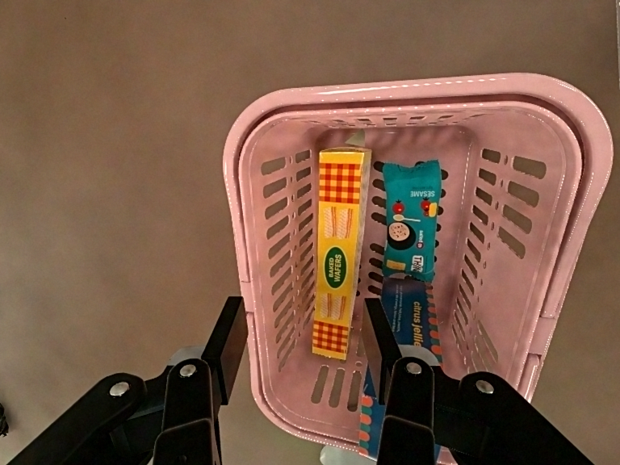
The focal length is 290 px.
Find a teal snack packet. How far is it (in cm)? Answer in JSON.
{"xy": [417, 250], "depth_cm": 28.6}
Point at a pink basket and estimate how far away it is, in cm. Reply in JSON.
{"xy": [529, 312], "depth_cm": 17.1}
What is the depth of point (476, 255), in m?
0.312
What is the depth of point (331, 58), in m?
0.285
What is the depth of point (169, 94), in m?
0.344
